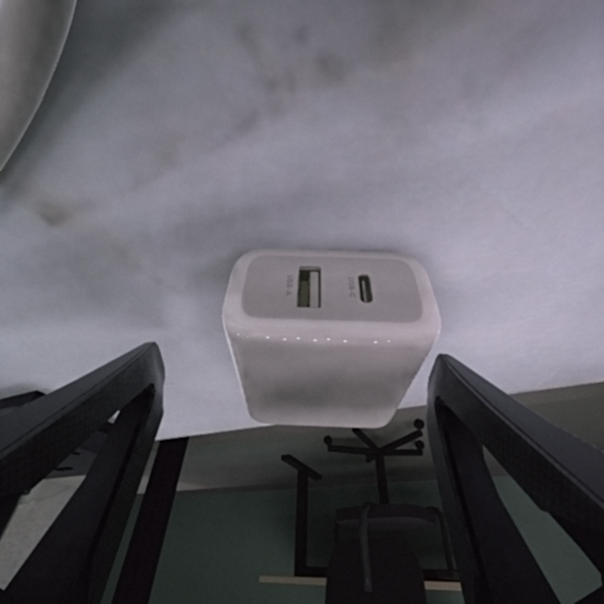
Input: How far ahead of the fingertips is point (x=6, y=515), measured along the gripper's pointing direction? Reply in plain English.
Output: In the pointing direction, the distance still to close between the jaws and point (x=6, y=515) is 0.5 in.
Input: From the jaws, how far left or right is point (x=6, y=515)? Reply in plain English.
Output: The off-center distance of point (x=6, y=515) from the gripper centerline is 6.4 in left.
